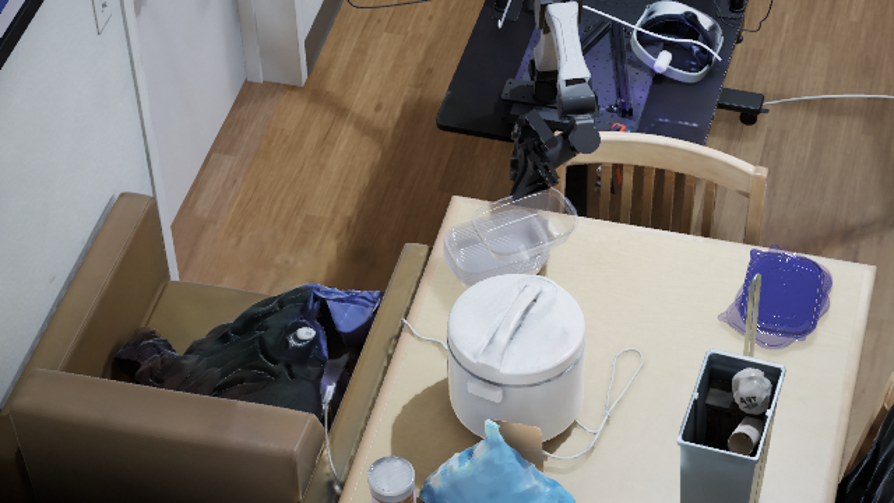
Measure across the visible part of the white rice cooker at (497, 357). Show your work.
Actual size: about 26.2 cm
Opposite edges: (447, 357), (585, 357)
Size in the image = 585 - 447 = 138 px
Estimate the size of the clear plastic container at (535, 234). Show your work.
Actual size: about 21.0 cm
Opposite edges: (477, 240), (574, 208)
Size in the image = sqrt((574 - 477)^2 + (240 - 208)^2) = 102 px
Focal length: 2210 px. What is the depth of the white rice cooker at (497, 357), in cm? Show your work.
Depth = focal length * actual size / size in the image = 2210 * 26.2 / 138 = 419.6 cm
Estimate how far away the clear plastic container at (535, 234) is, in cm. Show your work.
Depth = focal length * actual size / size in the image = 2210 * 21.0 / 102 = 455.0 cm
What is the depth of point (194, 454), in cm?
423.8
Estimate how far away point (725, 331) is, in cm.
446.0
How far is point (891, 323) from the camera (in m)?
5.499
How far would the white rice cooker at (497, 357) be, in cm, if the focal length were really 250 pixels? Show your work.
Depth = focal length * actual size / size in the image = 250 * 26.2 / 138 = 47.5 cm
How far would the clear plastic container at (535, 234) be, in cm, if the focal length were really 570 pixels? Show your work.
Depth = focal length * actual size / size in the image = 570 * 21.0 / 102 = 117.4 cm
